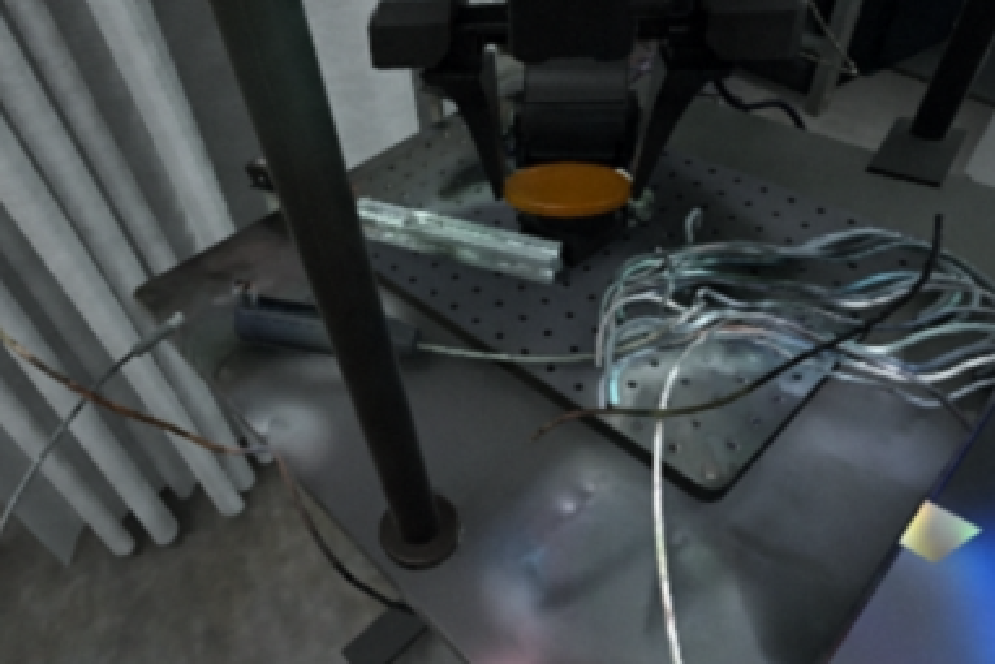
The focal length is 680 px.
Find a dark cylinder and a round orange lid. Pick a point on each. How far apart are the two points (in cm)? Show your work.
Dark cylinder: pixel (282, 321), depth ≈ 52.2 cm
Round orange lid: pixel (571, 199), depth ≈ 34.8 cm
Difference in the image plane ≈ 19.6 cm
Depth difference = 52.2 - 34.8 = 17.4 cm
Straight-line distance = sqrt(difference in the image plane^2 + depth difference^2) = sqrt(19.6^2 + 17.4^2) = 26.2 cm
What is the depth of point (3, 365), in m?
1.118
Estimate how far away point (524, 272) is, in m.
0.546
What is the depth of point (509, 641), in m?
0.372
